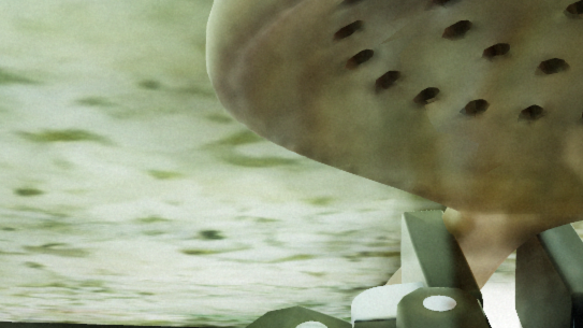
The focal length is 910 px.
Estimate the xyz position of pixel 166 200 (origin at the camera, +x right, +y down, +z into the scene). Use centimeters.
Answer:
(-2.4, 0.7, 17.5)

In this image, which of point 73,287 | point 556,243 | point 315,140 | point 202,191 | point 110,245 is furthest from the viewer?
point 73,287

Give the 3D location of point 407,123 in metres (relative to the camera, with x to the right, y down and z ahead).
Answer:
(0.013, -0.005, 0.102)

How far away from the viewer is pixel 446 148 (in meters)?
0.109

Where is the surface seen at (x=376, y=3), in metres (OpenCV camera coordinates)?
(0.007, -0.013, 0.075)

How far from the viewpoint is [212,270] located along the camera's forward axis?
239 mm

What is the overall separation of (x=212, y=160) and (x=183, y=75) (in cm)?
3.5

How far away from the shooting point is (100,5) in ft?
0.329

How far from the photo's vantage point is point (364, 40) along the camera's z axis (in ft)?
0.270

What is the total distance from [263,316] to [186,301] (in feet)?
0.549

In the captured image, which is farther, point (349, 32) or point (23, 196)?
point (23, 196)

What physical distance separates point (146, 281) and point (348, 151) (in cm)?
16.1

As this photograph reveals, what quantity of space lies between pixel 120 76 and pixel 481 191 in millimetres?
49

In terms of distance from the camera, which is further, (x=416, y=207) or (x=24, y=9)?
(x=416, y=207)

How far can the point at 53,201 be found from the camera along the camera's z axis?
0.574 feet

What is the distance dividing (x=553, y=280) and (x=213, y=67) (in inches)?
3.54

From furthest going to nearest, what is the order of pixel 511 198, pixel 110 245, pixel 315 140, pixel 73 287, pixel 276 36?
pixel 73 287 > pixel 110 245 > pixel 511 198 > pixel 315 140 > pixel 276 36

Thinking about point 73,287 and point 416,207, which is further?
point 73,287

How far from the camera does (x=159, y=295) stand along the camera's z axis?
274 millimetres

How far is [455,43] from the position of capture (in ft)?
0.291

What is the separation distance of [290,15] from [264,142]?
81 mm

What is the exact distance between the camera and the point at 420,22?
83mm

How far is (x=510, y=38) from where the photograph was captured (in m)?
0.089
